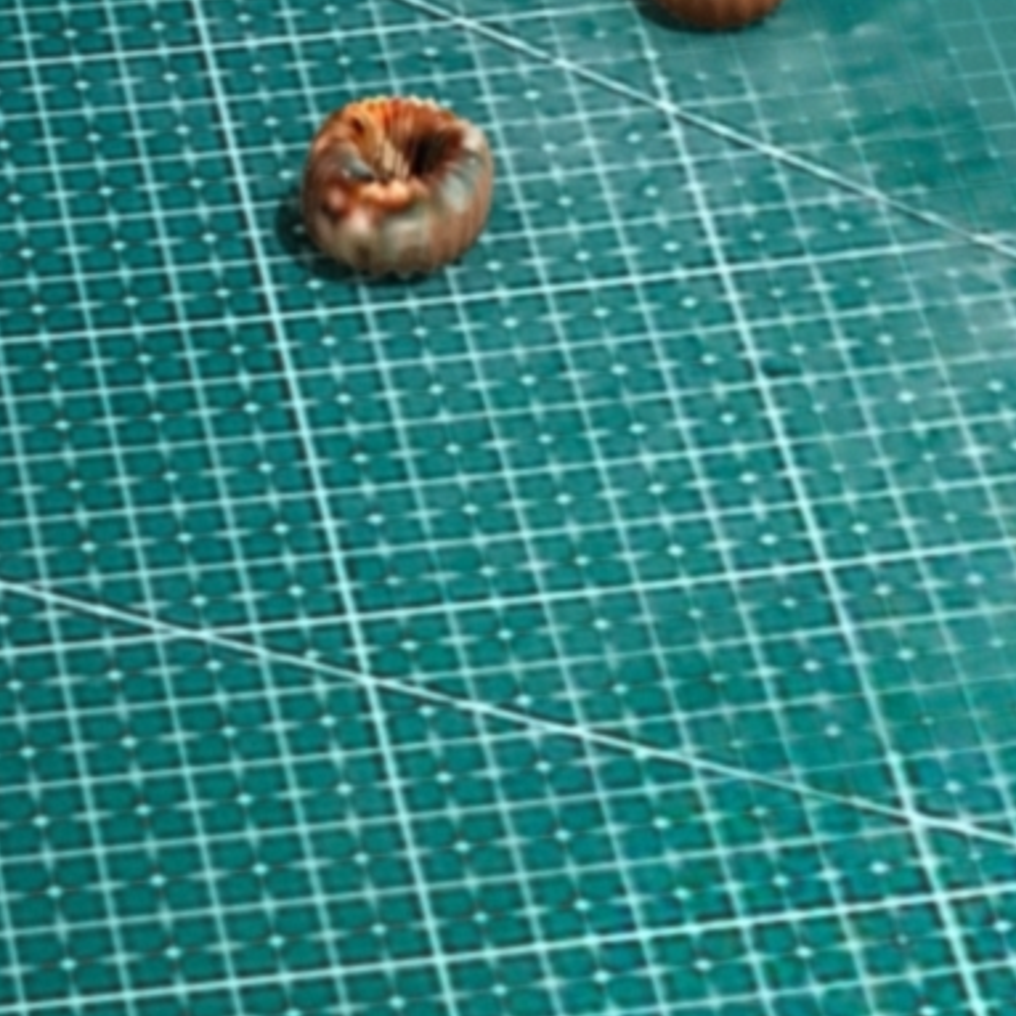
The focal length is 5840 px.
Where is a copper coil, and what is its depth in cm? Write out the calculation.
Location: (370, 216)
Opposite edges: (300, 185), (492, 185)
Apparent size = 492 - 300 = 192 px
Physical size ≈ 2.1 cm
Distance = focal length * physical size / apparent size = 5840 * 2.1 / 192 = 63.9 cm
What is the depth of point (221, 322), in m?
0.633
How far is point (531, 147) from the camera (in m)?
0.660
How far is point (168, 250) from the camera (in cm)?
64.1
